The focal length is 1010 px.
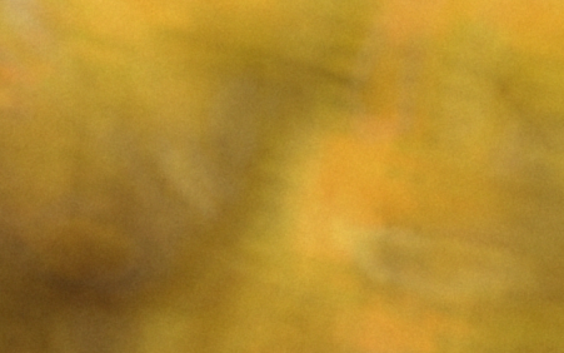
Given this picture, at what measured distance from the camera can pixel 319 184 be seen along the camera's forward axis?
0.074 m

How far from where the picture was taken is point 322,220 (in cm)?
7.4

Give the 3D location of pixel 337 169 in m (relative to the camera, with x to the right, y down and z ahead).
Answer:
(0.004, 0.000, 0.074)

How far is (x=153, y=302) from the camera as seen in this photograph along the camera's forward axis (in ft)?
0.230

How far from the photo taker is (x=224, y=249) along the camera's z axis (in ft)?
0.233

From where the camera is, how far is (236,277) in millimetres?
72

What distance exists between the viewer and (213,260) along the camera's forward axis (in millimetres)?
71

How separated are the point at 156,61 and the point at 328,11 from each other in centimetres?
1.3

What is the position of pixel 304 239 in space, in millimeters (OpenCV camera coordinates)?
(2, 5, 73)

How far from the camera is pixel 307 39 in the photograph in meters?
0.073

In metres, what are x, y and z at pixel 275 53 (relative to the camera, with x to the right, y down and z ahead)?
(-0.001, -0.009, 0.073)

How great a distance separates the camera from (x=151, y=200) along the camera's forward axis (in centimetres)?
7.1

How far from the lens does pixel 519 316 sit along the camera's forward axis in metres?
0.073
